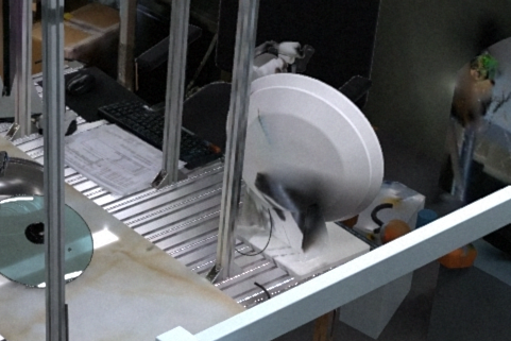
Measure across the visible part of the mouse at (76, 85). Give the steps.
Actual span ~ 9.7 cm
Endpoints: (64, 92), (95, 77)
Apparent span = sqrt((95 - 64)**2 + (92 - 77)**2) = 34 px
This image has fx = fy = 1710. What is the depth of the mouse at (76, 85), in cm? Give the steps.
Distance = focal length * actual span / apparent span = 1710 * 9.7 / 34 = 487.9 cm
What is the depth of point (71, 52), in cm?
565.3
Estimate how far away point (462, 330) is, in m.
4.879
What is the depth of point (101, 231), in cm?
404.2
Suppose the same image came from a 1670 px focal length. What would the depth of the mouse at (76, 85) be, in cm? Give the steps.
Distance = focal length * actual span / apparent span = 1670 * 9.7 / 34 = 476.4 cm
